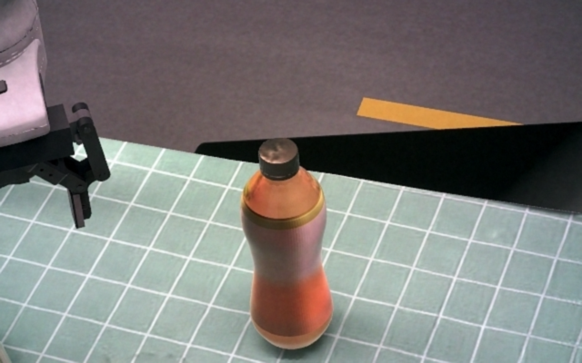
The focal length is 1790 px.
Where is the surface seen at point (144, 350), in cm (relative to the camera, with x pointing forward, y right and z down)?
(150.8, -12.4, 14.3)

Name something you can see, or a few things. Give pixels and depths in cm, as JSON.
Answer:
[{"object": "orange drink bottle", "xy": [284, 243], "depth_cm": 139.4}]

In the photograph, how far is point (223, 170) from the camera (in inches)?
65.46

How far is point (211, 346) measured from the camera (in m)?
1.507

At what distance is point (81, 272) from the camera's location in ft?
5.177

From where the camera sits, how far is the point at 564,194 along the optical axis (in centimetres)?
253.7

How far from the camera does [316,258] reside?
1432 mm

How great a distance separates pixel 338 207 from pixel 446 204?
0.097 m

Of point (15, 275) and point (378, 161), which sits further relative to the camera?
point (378, 161)

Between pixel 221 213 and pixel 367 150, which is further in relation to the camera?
pixel 367 150

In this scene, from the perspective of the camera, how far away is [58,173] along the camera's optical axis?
1.295 m

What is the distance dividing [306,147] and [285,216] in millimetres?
1259

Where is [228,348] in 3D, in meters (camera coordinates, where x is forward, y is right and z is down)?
(1.503, -0.052, 0.141)

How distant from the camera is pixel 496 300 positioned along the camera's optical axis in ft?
5.006

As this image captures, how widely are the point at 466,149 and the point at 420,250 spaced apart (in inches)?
41.57

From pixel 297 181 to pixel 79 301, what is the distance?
0.275 meters

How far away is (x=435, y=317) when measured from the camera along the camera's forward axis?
1.517 metres
